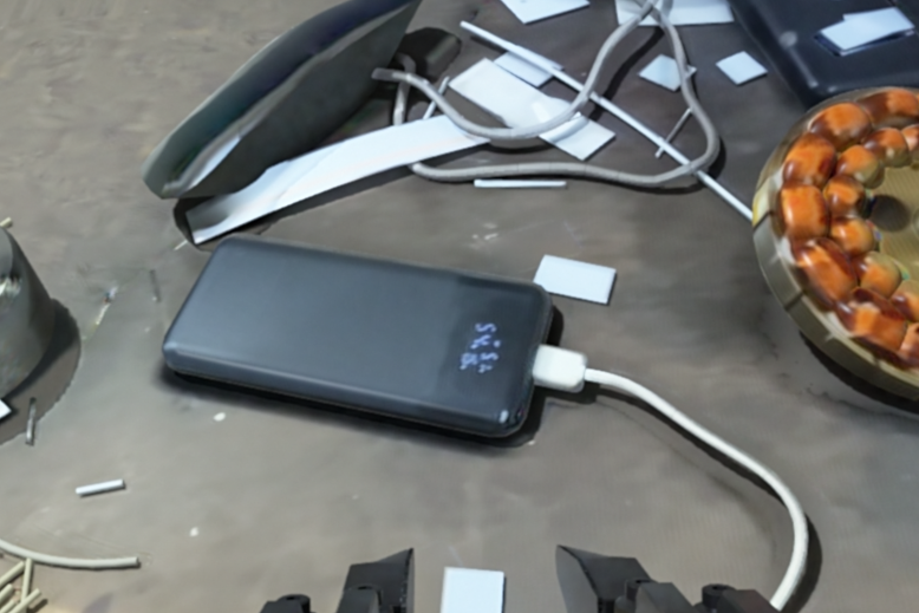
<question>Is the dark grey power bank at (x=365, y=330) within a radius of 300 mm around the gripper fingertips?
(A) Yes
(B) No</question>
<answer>(A)</answer>
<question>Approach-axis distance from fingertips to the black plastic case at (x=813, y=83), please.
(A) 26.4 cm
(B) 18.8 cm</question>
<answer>(B)</answer>
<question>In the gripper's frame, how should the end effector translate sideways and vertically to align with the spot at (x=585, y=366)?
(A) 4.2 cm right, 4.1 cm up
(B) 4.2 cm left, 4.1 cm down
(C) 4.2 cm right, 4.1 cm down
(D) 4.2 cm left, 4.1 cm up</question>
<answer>(A)</answer>
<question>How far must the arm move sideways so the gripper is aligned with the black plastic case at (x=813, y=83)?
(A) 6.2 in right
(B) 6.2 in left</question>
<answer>(A)</answer>
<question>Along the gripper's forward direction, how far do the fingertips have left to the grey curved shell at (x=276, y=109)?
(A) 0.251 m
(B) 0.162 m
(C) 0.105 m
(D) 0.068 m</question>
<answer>(B)</answer>
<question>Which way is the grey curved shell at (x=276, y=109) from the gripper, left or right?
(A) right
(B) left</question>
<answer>(B)</answer>
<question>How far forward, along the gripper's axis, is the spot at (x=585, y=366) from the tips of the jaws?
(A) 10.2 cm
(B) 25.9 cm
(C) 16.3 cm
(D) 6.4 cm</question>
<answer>(A)</answer>
